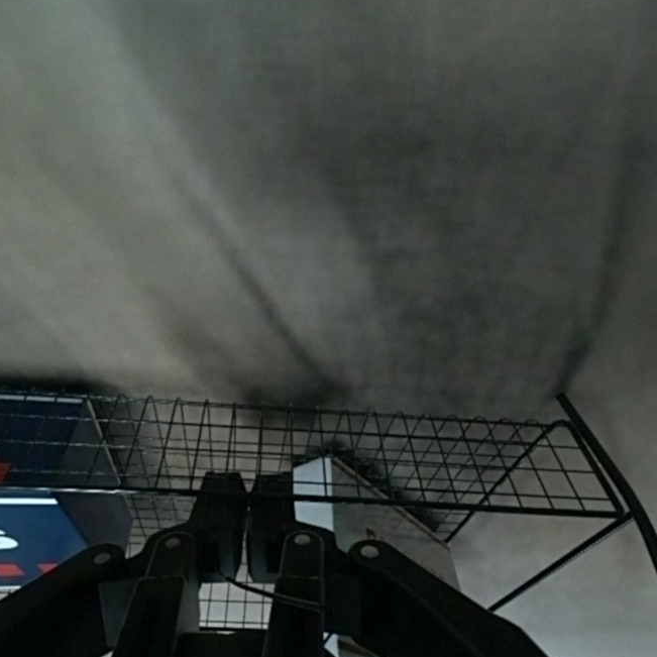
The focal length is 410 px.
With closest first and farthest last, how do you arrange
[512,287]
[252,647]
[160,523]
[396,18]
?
[252,647] < [396,18] < [512,287] < [160,523]

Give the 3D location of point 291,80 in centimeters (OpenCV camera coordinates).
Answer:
(-1.2, -6.4, 12.3)

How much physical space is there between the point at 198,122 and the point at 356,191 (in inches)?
2.04

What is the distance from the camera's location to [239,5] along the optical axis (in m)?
0.113

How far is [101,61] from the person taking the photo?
114mm

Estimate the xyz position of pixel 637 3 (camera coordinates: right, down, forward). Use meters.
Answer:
(0.071, -0.074, 0.126)

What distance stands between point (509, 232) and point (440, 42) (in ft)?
0.205

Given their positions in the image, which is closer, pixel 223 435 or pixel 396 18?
pixel 396 18

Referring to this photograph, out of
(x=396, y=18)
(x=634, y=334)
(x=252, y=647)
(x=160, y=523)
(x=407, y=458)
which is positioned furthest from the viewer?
(x=160, y=523)

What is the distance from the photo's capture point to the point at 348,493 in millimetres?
204

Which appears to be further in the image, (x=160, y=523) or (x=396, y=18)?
(x=160, y=523)

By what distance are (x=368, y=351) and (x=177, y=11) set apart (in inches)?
5.04

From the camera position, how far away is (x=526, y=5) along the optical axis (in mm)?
122

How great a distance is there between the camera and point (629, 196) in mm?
156

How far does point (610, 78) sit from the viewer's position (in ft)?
0.442

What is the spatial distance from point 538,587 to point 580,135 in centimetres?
41.8

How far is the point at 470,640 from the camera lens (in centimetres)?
7.7

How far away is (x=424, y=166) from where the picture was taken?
5.57 inches

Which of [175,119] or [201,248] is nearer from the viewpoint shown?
[175,119]

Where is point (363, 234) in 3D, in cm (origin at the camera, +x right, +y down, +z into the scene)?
(1.0, -3.0, 15.3)

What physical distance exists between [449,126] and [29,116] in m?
0.121

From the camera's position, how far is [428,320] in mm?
178

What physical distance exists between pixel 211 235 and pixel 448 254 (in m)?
0.085
